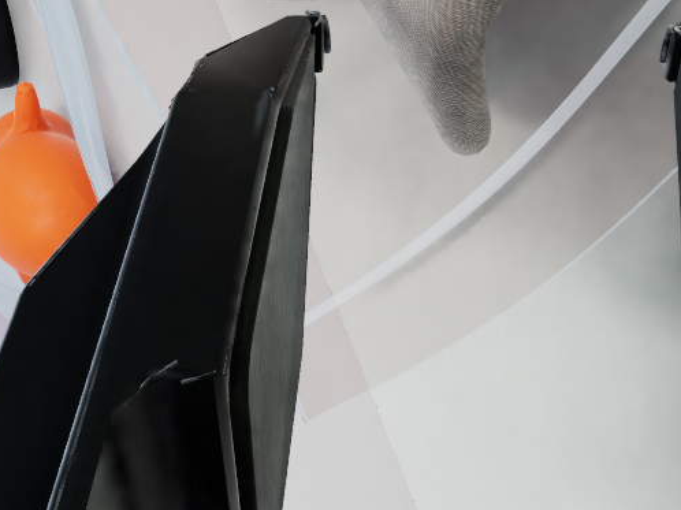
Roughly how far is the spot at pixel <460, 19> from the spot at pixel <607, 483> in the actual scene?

approximately 91 mm

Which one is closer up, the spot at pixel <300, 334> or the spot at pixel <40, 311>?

the spot at pixel <40, 311>

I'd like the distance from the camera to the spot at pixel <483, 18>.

approximately 94 mm

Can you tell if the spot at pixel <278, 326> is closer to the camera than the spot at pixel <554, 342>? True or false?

true

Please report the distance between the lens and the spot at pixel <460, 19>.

approximately 95 mm

